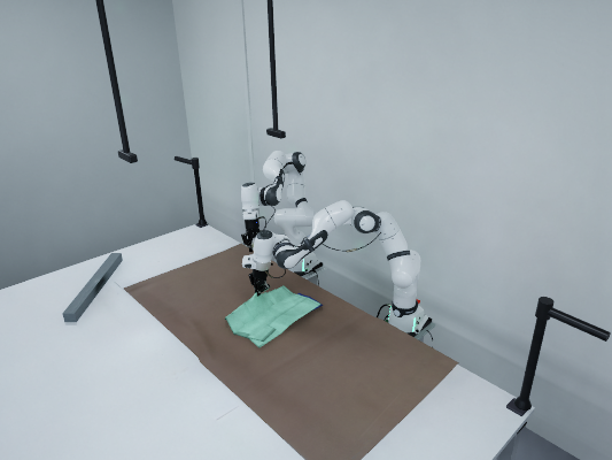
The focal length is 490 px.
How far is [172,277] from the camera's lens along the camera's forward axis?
8.974 feet

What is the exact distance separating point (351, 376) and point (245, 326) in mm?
585

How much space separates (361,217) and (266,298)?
651mm

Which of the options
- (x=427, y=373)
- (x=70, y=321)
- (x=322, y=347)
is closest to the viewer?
(x=427, y=373)

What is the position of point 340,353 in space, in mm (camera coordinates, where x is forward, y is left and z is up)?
(2120, -150, -539)

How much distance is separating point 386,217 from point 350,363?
0.667m

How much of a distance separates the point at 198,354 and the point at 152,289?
0.651 m

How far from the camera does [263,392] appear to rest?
6.295ft

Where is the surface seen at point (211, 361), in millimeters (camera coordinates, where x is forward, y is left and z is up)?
(2091, 403, -564)

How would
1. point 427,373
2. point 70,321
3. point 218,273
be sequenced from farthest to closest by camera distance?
point 218,273 > point 70,321 > point 427,373

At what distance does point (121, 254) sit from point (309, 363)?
57.43 inches

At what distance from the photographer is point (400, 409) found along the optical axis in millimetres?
1823

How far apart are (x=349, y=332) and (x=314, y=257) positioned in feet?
2.765

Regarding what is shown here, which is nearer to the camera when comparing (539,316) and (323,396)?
(539,316)

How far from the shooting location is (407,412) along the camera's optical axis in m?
1.812

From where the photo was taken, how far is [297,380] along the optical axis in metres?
1.978

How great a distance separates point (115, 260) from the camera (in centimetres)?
282.7

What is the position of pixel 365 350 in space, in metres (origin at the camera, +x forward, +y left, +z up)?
(2.138, -0.262, -0.528)

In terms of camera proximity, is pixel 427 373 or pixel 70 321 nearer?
pixel 427 373

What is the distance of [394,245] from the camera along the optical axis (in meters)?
2.241

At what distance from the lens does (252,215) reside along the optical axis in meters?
2.461

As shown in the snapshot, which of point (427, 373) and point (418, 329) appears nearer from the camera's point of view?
point (427, 373)

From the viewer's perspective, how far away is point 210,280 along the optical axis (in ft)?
8.873
